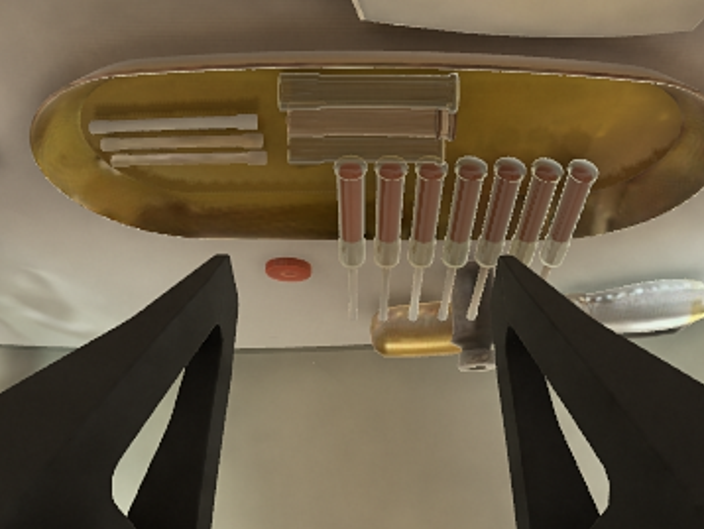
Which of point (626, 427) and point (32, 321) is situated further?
point (32, 321)

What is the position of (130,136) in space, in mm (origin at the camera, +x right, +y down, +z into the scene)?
(-67, -38, 157)

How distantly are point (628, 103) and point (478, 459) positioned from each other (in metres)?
0.284

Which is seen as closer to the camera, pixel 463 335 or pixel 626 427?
pixel 626 427

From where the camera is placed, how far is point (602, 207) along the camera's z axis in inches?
7.35

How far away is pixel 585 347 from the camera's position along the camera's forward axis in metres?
0.070

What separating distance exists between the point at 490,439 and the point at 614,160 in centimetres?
25.1

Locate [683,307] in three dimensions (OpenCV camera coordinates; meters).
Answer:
(0.172, 0.025, 0.257)

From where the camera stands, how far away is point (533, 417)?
0.097m

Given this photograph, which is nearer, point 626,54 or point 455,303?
point 626,54

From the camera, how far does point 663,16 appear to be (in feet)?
0.324

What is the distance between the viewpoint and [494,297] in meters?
0.114

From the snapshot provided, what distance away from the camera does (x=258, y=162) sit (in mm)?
162

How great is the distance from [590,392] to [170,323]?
0.059 m

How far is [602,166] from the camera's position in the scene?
169 millimetres

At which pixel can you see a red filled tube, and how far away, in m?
(351, 256), 0.188 m

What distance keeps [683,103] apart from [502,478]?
0.288 meters

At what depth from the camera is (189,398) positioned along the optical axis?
0.101m
